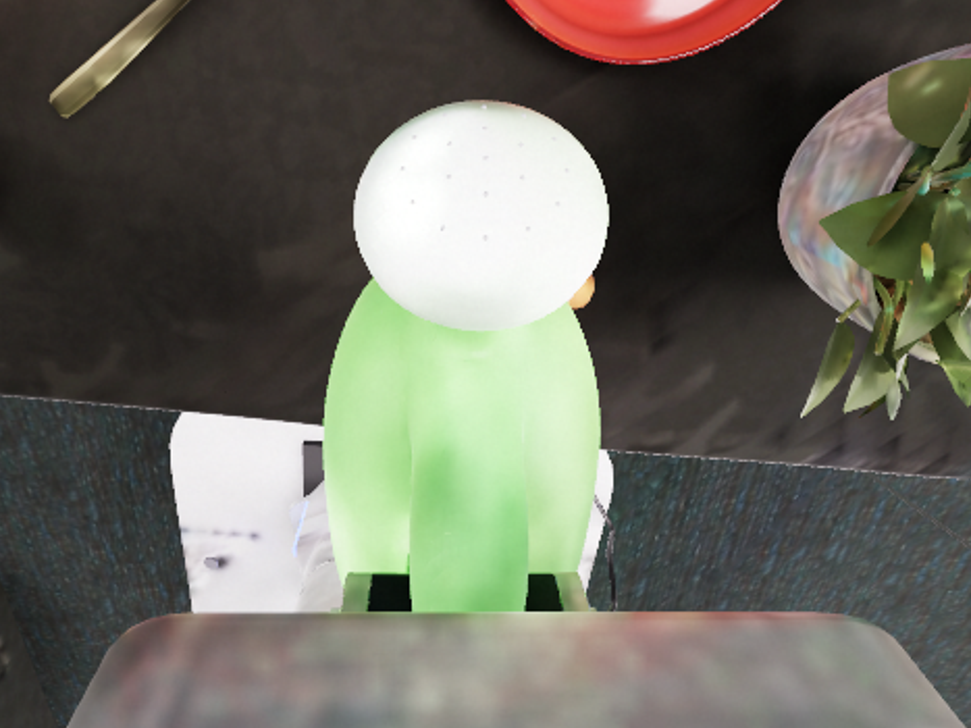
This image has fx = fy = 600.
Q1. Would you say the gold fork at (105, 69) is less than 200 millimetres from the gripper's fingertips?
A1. No

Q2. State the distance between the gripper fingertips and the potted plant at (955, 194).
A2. Approx. 231 millimetres

